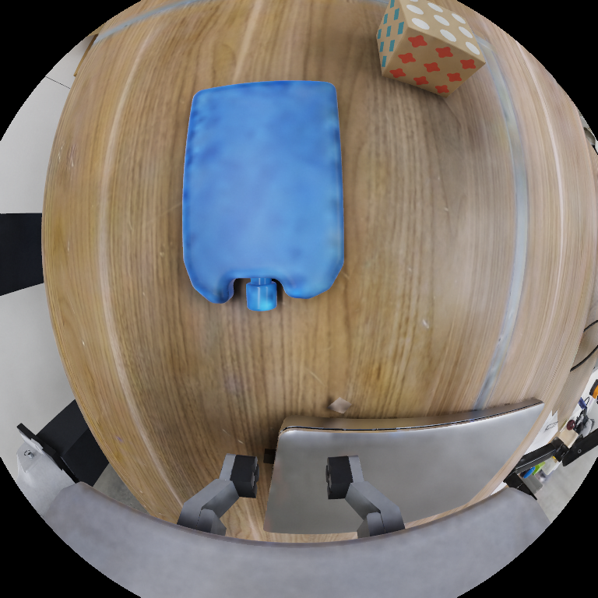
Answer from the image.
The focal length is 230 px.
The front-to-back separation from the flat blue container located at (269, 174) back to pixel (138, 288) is 0.035 m.
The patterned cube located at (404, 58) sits 0.080 m from the camera.
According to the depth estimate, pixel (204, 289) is 0.121 m from the camera.
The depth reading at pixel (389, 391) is 0.165 m.
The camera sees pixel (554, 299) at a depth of 0.150 m.
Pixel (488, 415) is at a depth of 0.160 m.
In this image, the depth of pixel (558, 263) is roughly 0.140 m.
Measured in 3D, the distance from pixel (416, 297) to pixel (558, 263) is 0.213 m.
